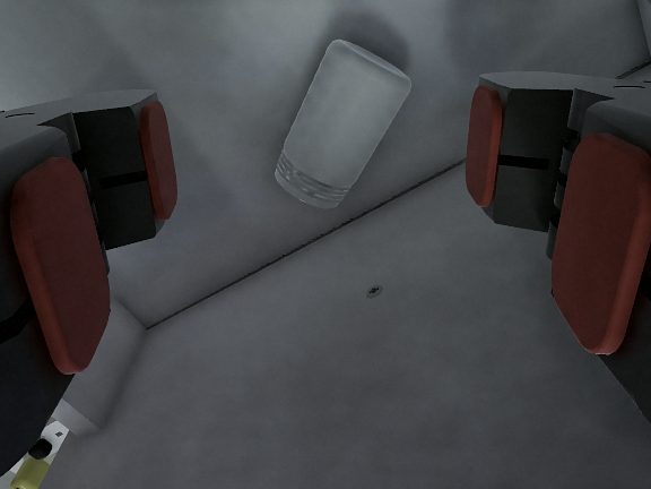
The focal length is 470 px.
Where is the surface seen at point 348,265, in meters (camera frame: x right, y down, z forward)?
(0.011, 0.010, 0.235)

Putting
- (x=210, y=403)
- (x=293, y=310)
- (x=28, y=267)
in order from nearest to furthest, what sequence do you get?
(x=28, y=267)
(x=210, y=403)
(x=293, y=310)

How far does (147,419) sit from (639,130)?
224mm

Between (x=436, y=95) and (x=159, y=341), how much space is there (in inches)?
8.23

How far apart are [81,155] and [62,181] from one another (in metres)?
0.048

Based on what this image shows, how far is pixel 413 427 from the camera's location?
14.3 cm

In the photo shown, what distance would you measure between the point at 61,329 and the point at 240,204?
0.196m

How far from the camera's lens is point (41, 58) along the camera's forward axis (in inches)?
8.76

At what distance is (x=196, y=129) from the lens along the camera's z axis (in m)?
0.242

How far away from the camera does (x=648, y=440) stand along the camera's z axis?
10.9 cm

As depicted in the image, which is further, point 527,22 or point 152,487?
point 527,22

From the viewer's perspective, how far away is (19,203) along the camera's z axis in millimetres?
64

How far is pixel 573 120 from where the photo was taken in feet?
0.356

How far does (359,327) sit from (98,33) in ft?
0.594

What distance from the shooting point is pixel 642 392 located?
0.070 metres

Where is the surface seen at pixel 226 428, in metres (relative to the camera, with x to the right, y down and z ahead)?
(-0.040, 0.073, 0.187)

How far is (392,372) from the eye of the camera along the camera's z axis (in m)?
0.164

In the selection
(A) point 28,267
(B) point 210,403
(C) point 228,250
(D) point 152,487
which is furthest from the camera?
(C) point 228,250

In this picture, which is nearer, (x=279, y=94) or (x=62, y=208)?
(x=62, y=208)

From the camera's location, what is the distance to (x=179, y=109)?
23.7 cm

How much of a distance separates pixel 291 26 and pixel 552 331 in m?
0.170

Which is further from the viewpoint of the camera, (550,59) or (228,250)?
(228,250)

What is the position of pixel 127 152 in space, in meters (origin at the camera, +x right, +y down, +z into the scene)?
(-0.054, -0.025, 0.126)
